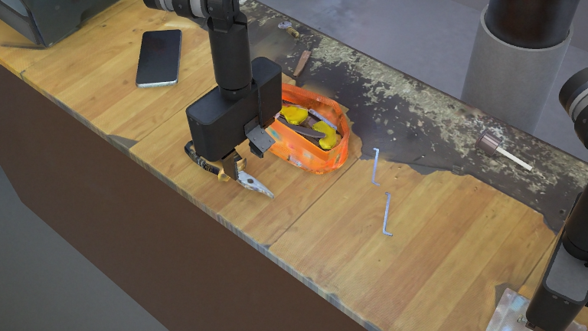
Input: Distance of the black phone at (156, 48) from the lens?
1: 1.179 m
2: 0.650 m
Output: 1: 1.179 m
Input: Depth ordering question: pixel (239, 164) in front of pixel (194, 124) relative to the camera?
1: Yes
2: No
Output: 2: No
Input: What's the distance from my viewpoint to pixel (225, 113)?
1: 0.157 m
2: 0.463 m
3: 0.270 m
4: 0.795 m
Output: 4: 0.795 m
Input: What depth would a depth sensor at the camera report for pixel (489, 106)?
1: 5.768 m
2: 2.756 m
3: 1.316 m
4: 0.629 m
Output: 3: 1.316 m
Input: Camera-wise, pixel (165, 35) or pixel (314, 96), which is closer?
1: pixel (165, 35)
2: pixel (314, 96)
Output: 2: pixel (314, 96)
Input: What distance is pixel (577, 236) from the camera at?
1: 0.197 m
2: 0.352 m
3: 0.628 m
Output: 3: 0.628 m
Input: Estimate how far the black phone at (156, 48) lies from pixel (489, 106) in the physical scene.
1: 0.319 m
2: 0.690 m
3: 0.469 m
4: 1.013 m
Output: 2: 0.690 m
